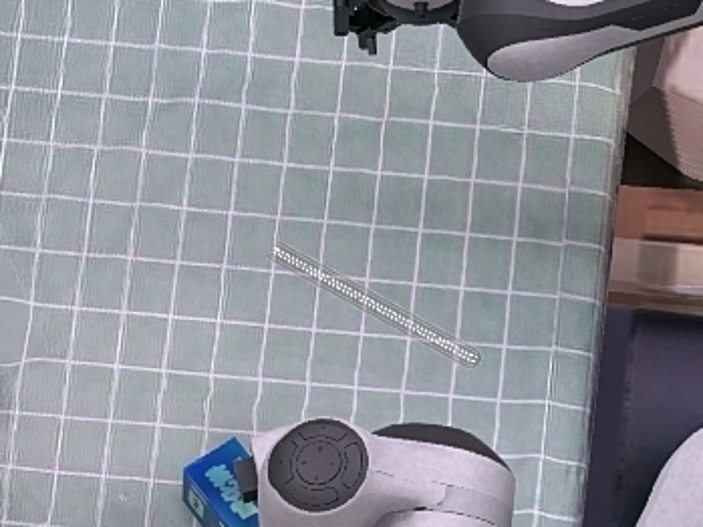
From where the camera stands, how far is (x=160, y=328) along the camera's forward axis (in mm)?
4696

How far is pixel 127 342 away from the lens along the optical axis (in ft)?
15.390

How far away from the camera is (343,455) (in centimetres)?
399.7

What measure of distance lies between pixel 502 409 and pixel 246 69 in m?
0.366

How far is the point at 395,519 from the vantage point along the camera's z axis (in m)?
4.027

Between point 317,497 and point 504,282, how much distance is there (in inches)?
29.44

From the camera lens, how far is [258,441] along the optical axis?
13.667ft

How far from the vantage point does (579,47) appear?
4176 millimetres

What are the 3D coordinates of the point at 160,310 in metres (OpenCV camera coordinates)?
(-0.156, 0.038, 4.702)

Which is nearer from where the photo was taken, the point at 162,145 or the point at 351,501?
the point at 351,501

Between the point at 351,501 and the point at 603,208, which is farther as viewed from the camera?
the point at 603,208

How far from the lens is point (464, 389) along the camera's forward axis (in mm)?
4673

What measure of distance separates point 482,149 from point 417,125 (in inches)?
2.24

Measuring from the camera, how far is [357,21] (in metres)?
4.445

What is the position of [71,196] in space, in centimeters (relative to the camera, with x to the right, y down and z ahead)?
(-22.9, -5.5, 473.9)

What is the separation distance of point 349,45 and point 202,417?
1.143 feet

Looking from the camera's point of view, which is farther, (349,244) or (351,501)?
(349,244)
